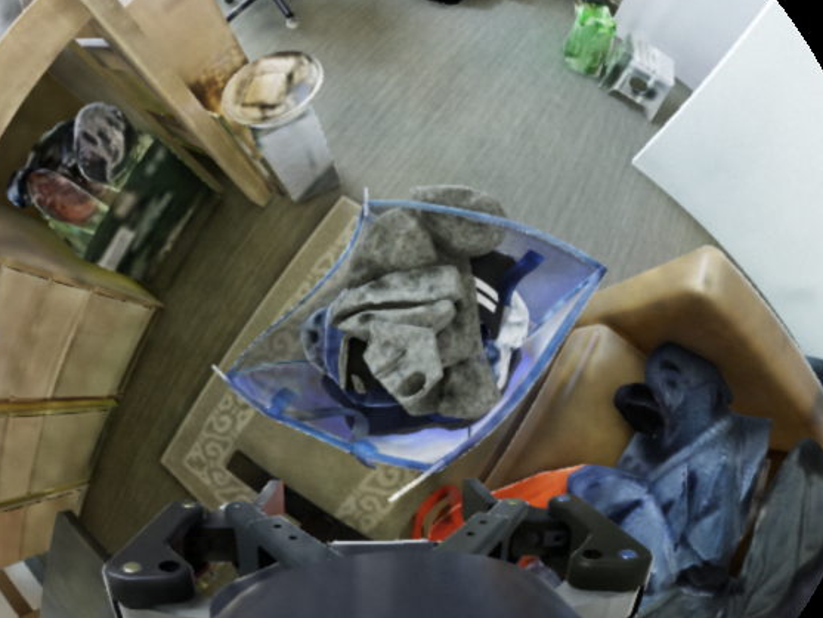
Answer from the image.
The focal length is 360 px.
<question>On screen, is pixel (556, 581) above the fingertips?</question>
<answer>no</answer>
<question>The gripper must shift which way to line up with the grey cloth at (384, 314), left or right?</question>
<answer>right</answer>
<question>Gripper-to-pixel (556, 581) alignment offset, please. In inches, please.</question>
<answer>10.3 inches to the right / 9.7 inches down</answer>
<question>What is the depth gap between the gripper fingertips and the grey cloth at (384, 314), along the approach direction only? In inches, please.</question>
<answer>9.7 inches</answer>
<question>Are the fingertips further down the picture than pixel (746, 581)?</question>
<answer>no</answer>
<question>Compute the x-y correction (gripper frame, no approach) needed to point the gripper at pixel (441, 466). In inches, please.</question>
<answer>3.2 inches to the right / 1.9 inches down</answer>
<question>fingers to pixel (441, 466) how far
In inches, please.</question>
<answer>9.2 inches</answer>
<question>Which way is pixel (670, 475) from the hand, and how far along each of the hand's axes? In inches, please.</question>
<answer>15.9 inches to the right / 3.8 inches down / 6.7 inches forward</answer>
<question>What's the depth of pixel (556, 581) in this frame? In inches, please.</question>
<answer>14.2 inches</answer>
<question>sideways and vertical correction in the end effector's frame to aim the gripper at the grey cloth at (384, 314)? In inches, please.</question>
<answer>0.8 inches to the right / 5.0 inches up</answer>
